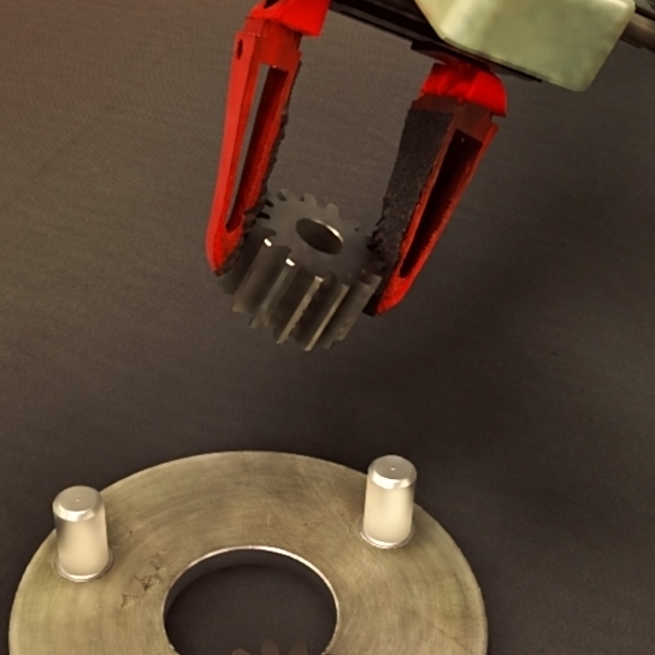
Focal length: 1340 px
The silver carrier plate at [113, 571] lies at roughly 396 millimetres from the camera.
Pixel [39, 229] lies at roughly 554 millimetres from the camera.
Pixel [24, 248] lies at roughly 542 millimetres from the camera.
